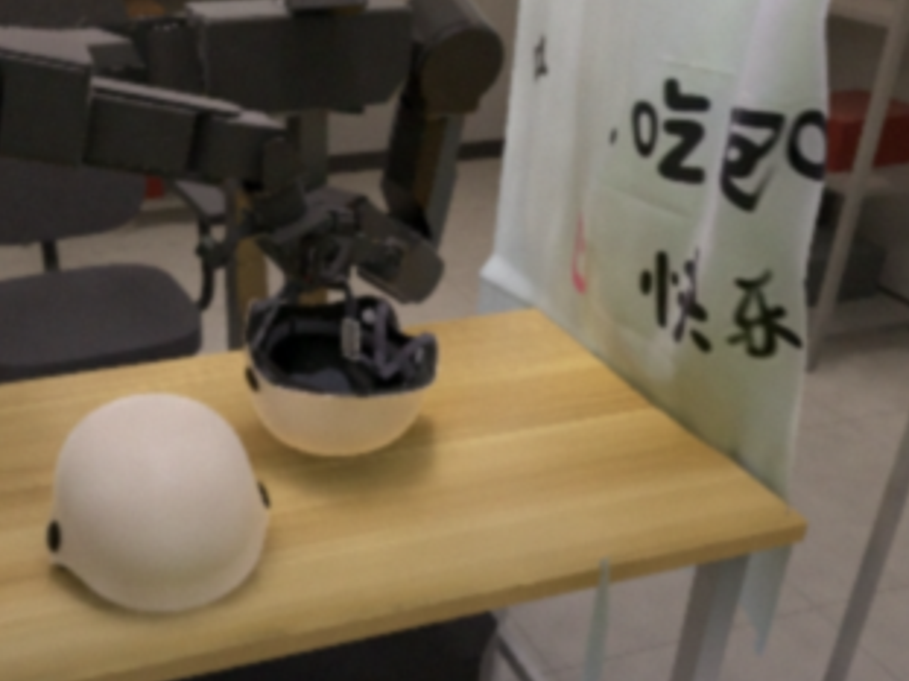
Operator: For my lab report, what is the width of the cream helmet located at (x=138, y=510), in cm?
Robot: My estimate is 22.0 cm.
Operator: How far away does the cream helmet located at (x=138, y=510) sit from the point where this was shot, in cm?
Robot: About 104.6 cm from the camera.
